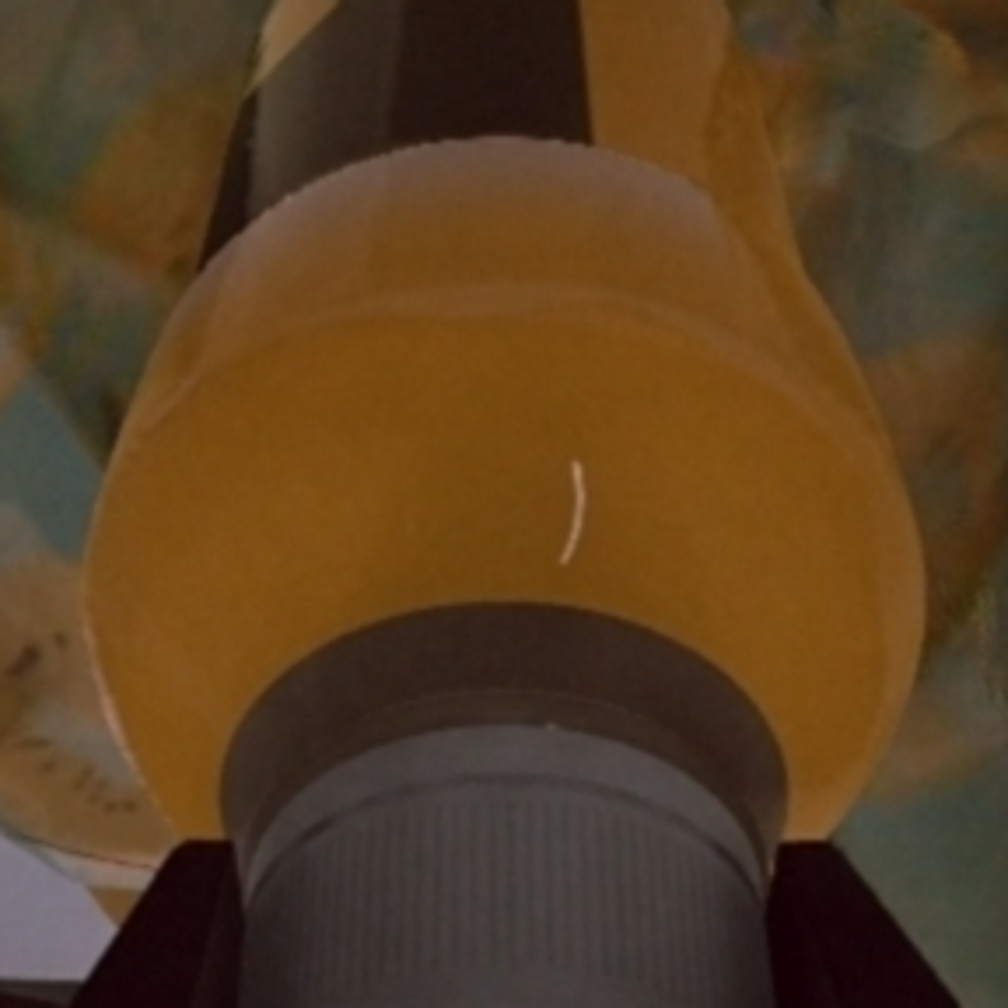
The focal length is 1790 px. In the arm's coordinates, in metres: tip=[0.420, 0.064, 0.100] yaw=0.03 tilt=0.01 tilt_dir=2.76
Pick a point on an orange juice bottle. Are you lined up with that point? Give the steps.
Orange juice bottle: pixel (442, 449)
Spot straight below the gripper: above the picture
Gap right in the picture ~ -0.003 m
Gap up in the picture ~ 0.020 m (as if seen from straight overhead; perspective puts the point's pixel below the landing spot)
Picture right, in the arm's axes = (cos(yaw), sin(yaw)) = (cos(0.03), sin(0.03)) = (1.000, 0.030)
Picture up, in the arm's axes = (-sin(yaw), cos(yaw)) = (-0.030, 1.000)
Move = gap right * picture right + gap up * picture up = -0.003 * (1.000, 0.030) + 0.020 * (-0.030, 1.000) = (-0.004, 0.020) m
Target = tip + move = (0.420, 0.064) + (-0.004, 0.020) = (0.416, 0.084) m
Length of the move = sqrt((-0.004)**2 + 0.020**2) = 0.02040 m
Lined up (within 0.02 m)? 0.02040 >= 0.02, so no
